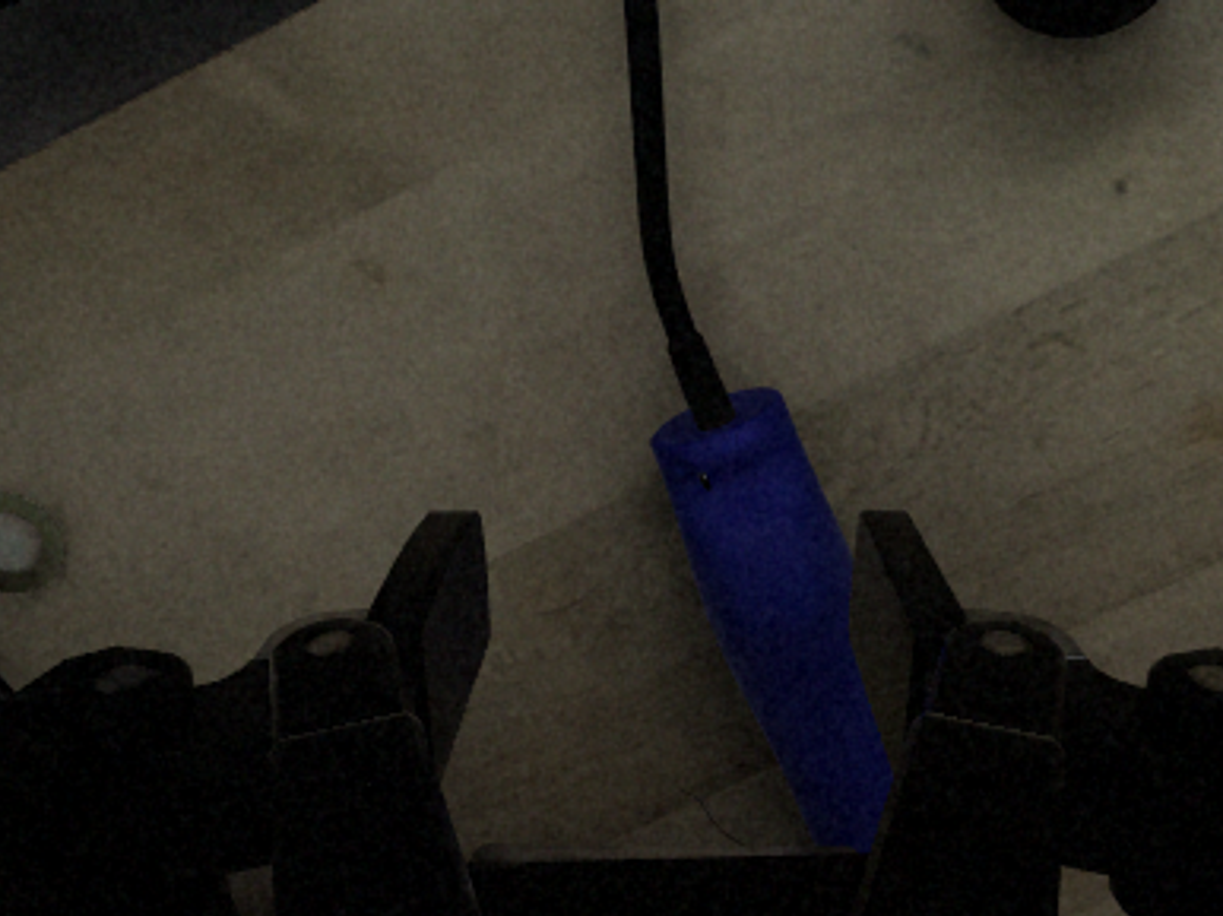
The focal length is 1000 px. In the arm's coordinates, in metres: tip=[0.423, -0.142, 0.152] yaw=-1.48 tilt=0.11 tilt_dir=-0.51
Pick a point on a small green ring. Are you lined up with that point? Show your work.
Small green ring: pixel (7, 546)
Where the gripper would land: (642, 417)
Gap right in the picture ~ -0.163 m
Gap up in the picture ~ -0.031 m
Picture right, in the arm's axes = (cos(yaw), sin(yaw)) = (cos(-1.48), sin(-1.48)) = (0.091, -0.996)
Picture up, in the arm's axes = (-sin(yaw), cos(yaw)) = (0.996, 0.091)
Move = gap right * picture right + gap up * picture up = -0.163 * (0.091, -0.996) + (-0.031) * (0.996, 0.091) = (-0.046, 0.160) m
Goal = tip + move = (0.423, -0.142) + (-0.046, 0.160) = (0.377, 0.018) m
Distance to move = sqrt((-0.046)**2 + 0.160**2) = 0.166 m
Lined up (within 0.02 m)? 0.166 >= 0.02, so no
